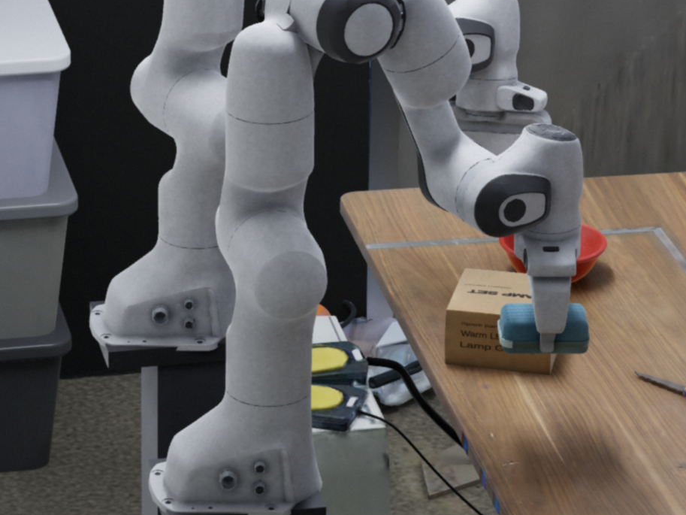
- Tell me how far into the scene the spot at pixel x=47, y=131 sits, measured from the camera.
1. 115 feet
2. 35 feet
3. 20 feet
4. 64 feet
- 3
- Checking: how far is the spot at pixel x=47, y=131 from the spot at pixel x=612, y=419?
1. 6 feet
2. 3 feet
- 1
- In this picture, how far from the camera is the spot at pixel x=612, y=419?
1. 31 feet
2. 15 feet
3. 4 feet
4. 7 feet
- 2
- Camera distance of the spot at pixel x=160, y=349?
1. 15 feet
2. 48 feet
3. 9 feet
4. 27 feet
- 1
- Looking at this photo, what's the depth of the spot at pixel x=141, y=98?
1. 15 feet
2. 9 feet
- 1
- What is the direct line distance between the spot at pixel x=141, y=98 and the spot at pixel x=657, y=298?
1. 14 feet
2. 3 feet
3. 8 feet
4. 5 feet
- 2
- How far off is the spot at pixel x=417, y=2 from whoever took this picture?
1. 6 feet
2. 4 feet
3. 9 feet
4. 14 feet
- 4
